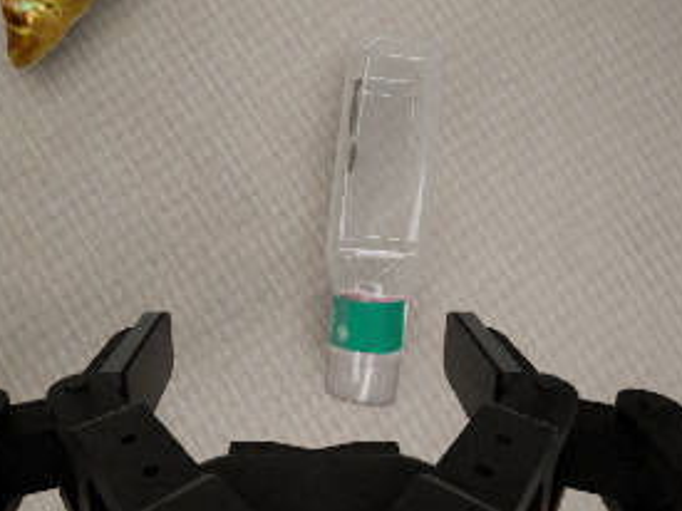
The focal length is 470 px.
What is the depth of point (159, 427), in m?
0.080
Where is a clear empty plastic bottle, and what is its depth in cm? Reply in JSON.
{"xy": [405, 155], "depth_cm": 25.9}
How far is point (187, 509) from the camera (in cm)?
6.1
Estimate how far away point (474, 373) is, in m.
0.122
